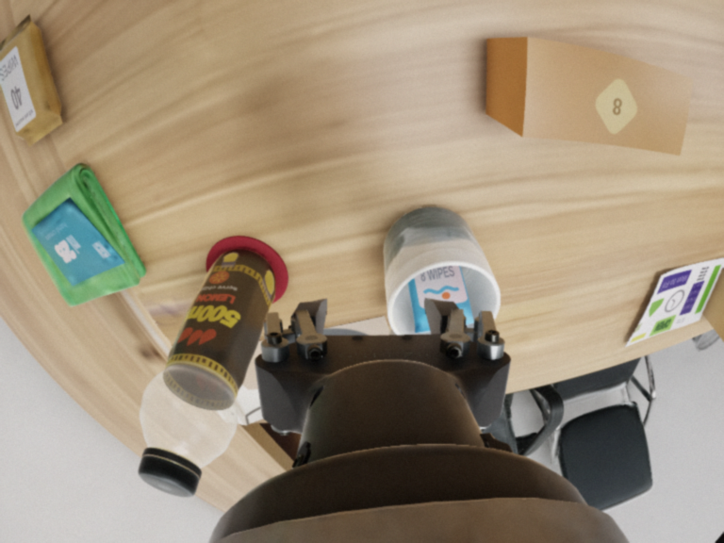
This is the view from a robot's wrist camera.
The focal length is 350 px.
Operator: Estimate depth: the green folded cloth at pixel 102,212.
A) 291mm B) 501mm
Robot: A)
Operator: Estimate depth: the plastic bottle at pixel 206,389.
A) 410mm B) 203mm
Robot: B)
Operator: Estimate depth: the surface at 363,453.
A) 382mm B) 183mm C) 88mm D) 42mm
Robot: D)
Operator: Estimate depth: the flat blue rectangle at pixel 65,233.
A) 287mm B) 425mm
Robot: A)
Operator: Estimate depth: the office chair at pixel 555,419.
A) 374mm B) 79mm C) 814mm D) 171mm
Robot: C)
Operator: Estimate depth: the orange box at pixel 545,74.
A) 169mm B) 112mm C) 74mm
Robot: A)
